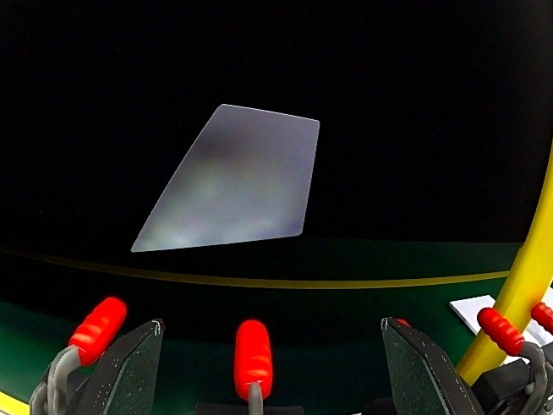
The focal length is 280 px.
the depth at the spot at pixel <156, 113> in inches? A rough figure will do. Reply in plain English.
6 in or so.

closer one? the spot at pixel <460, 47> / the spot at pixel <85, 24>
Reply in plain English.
The spot at pixel <85, 24> is closer.

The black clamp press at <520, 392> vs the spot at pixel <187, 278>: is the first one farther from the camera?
No

